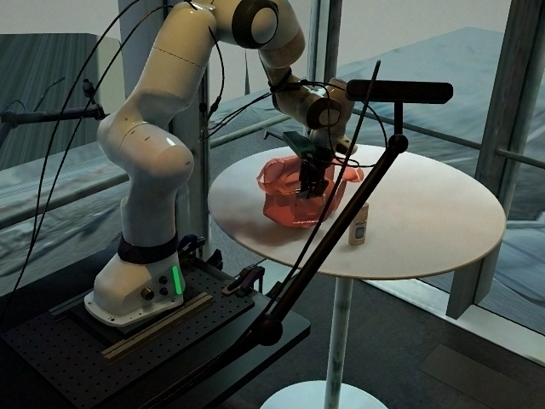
is the camera less than 0.95 meters away from the point at <109, 316>
Answer yes or no.
No

I want to know how far the white cylindrical container near <358, 227> is from the camera. Reply in plain English.
Roughly 1.63 meters from the viewpoint.

Under 2.4 meters from the camera, the point at <183, 262>? Answer yes or no.
Yes

Could you estimate how far the point at <240, 224> is from the camera? Reply in plain English.
Somewhere near 1.75 meters.

Which is nearer to the camera, would you say: the point at <381, 254> or the point at <538, 8>? Reply in plain English.
It looks like the point at <381, 254> is nearer.

